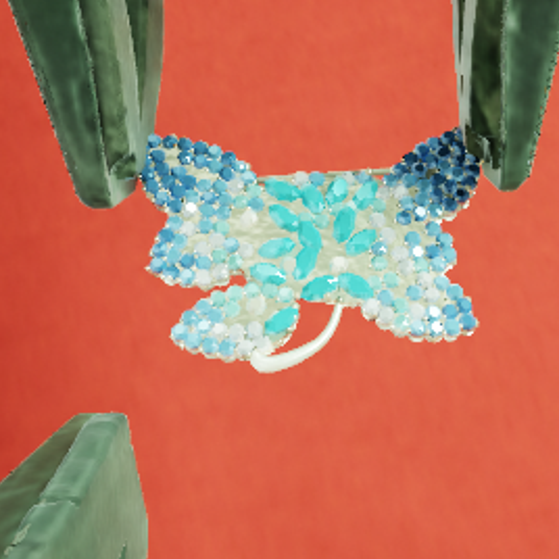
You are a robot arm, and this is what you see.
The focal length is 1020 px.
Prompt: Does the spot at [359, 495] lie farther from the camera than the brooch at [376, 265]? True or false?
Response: True

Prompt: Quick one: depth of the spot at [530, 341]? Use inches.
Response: ~9.8 in

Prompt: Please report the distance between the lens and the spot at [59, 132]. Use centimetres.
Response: ~10.6 cm

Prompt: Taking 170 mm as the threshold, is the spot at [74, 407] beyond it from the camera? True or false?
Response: True

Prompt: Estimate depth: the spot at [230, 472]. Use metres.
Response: ~0.241 m

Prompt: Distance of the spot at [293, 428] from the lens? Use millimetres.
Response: ~244 mm

